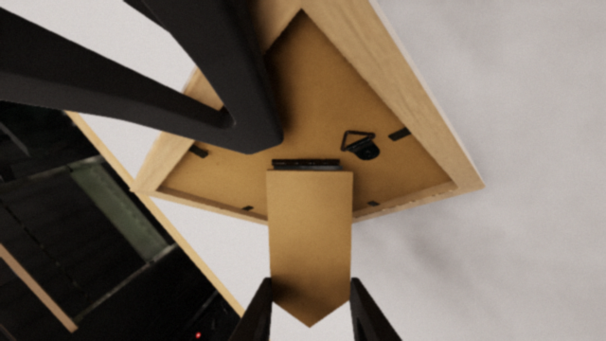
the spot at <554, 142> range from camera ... 95 mm
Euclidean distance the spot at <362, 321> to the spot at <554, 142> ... 117 mm
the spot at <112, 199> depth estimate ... 1329 mm
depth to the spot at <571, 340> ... 127 mm
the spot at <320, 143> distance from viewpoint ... 75 mm
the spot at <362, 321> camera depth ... 81 mm
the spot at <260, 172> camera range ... 92 mm
